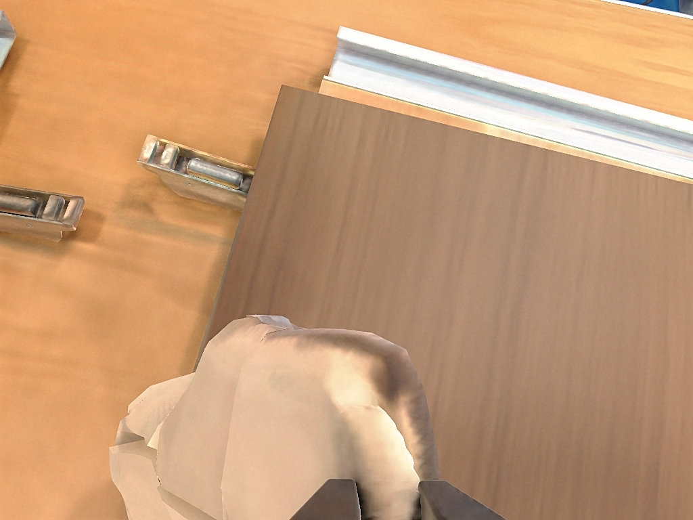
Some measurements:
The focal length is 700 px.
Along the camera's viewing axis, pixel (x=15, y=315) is 34.4 cm out.
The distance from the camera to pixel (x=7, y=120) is 38.3 cm.
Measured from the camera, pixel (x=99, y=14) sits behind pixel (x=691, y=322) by 7.7 cm.
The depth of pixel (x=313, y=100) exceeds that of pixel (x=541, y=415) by 4.8 cm.
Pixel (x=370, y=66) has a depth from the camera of 39.3 cm.
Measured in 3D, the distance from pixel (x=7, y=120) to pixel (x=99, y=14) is 8.5 cm.
